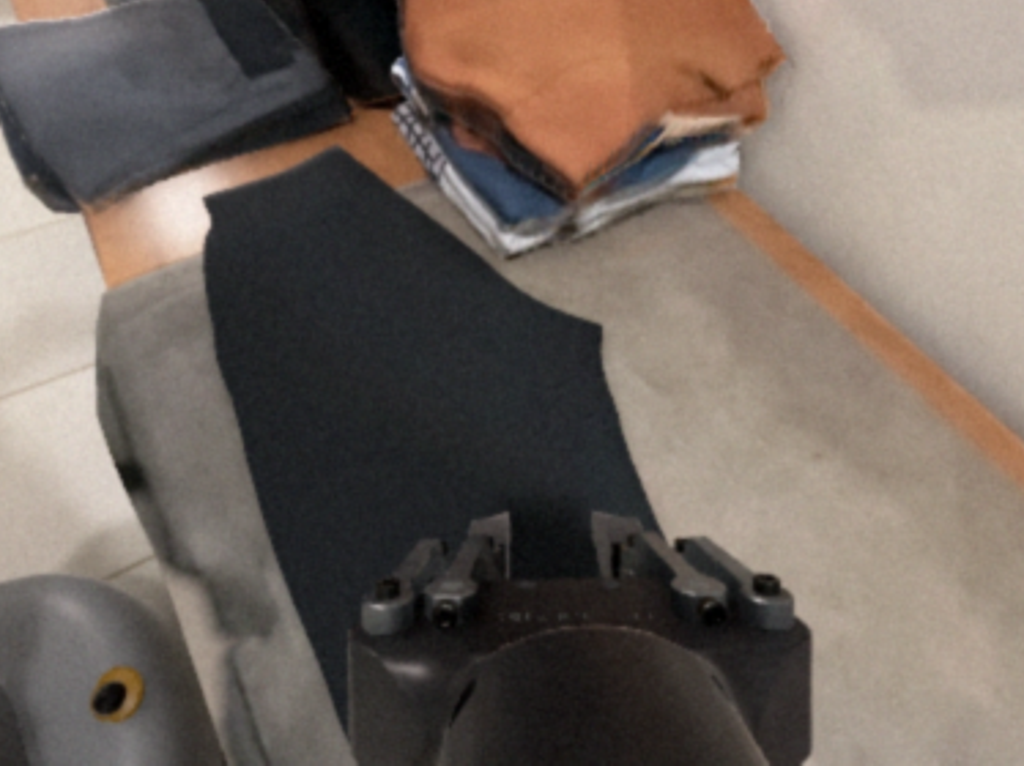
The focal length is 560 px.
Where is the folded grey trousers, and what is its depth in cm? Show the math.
Position in the image: (110, 102)
Edges: (19, 131), (273, 11)
Size in pixels = sqrt((273 - 19)^2 + (131 - 11)^2) = 281 px
True size: about 21.1 cm
Distance = focal length * true size / size in pixels = 560 * 21.1 / 281 = 42.0 cm
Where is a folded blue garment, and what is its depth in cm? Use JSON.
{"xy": [485, 170], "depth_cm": 38.1}
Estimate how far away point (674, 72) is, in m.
0.356
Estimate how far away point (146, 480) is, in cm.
31.0
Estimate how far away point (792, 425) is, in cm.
35.4
